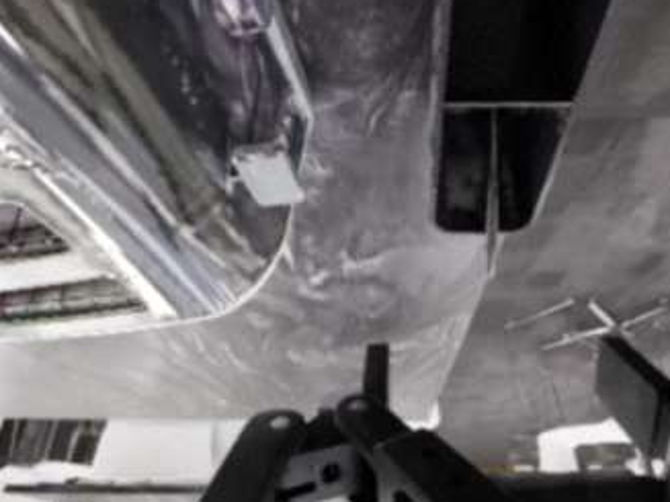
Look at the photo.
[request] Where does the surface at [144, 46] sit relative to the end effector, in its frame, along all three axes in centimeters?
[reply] left: 12 centimeters, up: 10 centimeters, forward: 2 centimeters
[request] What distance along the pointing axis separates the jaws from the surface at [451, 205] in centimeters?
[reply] approximately 14 centimeters
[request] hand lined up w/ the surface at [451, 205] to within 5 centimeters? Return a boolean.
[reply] true
